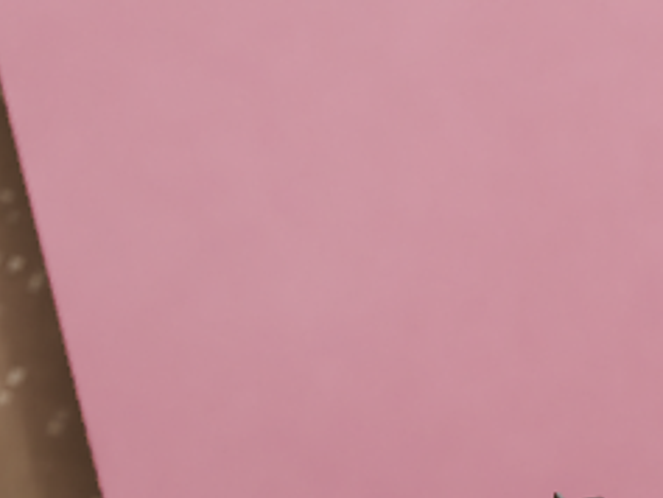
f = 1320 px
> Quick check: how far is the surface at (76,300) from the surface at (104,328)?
It comes to 0.5 centimetres.
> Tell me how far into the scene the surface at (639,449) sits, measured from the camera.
Approximately 19.8 centimetres.
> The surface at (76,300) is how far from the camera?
Somewhere near 18.4 centimetres.
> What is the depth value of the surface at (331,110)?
It's about 19.0 centimetres away.
